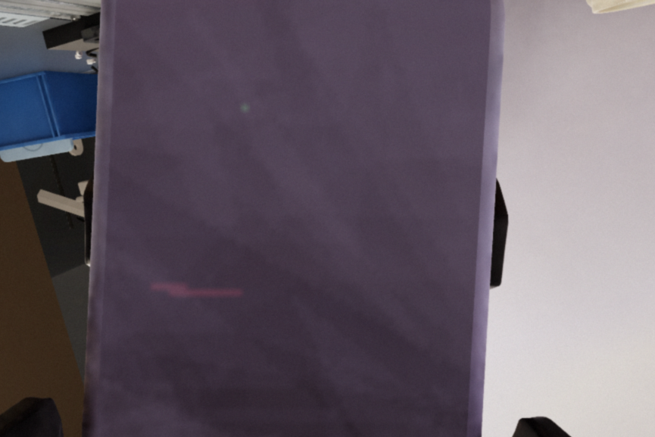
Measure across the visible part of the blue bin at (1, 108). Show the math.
Actual size ≈ 10.8 cm
Edge pixels: (10, 78), (21, 146)
Size in pixels = sqrt((21 - 10)^2 + (146 - 78)^2) = 69 px
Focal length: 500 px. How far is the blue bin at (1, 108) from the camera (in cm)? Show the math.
Depth = focal length * actual size / size in pixels = 500 * 10.8 / 69 = 78.3 cm
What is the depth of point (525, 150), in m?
0.674
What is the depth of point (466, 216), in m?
0.093
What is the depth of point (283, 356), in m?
0.093
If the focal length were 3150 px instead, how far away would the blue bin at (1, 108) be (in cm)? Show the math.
Depth = focal length * actual size / size in pixels = 3150 * 10.8 / 69 = 493.0 cm
